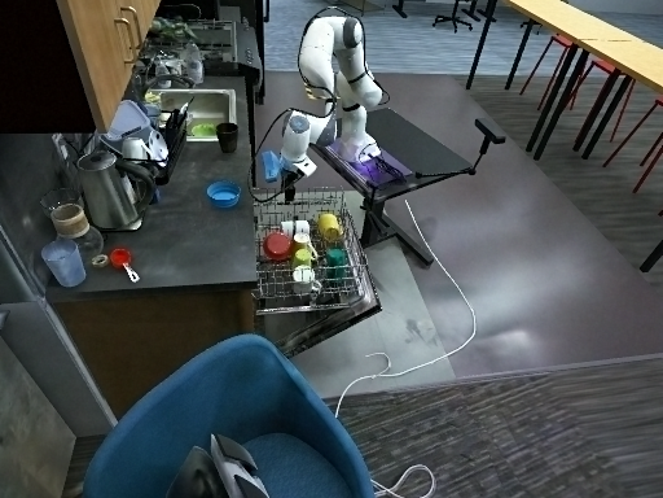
**Compute the depth of the cabinet door at (101, 70) in camera coordinates. Report lengths in m. Number only.**
0.92

**distance camera the spot at (96, 301)
Report lengths in m. Number only.**
1.30

**Which has the lower depth value, the spot at (29, 432) or the spot at (130, 18)?**
spot at (130, 18)

